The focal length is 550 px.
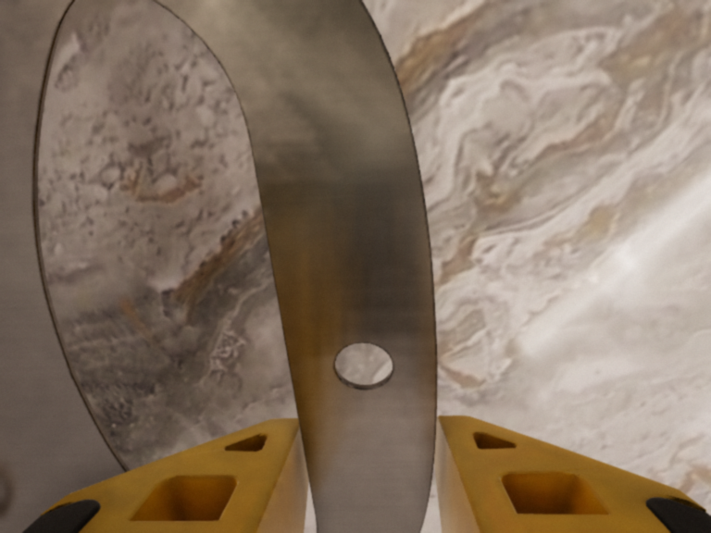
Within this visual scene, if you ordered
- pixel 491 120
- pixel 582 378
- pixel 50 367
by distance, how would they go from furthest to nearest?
pixel 582 378, pixel 491 120, pixel 50 367

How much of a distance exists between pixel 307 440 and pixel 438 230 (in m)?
0.050

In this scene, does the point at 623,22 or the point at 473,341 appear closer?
the point at 623,22

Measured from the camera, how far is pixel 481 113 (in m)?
0.103

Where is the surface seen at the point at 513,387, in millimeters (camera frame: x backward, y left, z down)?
(-127, -36, 28)

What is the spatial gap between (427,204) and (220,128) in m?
0.043

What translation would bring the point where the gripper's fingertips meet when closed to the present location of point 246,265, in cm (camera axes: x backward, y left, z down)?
(-2.0, 2.6, -2.9)

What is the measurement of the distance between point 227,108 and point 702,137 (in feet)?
0.289

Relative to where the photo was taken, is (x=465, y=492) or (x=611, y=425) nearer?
(x=465, y=492)

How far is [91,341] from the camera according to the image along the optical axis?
0.426ft

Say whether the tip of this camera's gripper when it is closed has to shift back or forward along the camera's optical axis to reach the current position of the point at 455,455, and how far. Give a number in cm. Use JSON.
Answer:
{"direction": "back", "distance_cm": 2.3}

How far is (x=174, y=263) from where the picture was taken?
12.0cm

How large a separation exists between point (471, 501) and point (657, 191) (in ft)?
0.242

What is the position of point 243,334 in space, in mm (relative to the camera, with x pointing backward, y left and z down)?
(-126, 25, 15)

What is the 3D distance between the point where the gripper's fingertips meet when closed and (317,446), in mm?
16

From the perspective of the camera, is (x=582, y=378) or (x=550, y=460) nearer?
(x=550, y=460)

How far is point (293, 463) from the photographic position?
0.265 feet

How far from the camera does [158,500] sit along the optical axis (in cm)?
7.0

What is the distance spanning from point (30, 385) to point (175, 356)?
1.90 inches

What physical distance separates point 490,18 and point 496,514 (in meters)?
0.079

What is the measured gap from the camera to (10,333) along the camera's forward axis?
0.078m

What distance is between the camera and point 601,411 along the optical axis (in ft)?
0.420

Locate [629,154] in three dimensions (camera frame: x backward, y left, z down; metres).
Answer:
(-0.104, -0.051, -0.021)

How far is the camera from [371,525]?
0.307 feet

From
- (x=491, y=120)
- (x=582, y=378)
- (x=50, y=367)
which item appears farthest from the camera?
(x=582, y=378)

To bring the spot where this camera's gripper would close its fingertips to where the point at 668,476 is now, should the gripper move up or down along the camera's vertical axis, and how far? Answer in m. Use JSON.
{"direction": "down", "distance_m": 0.022}

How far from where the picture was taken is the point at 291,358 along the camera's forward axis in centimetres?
7.7
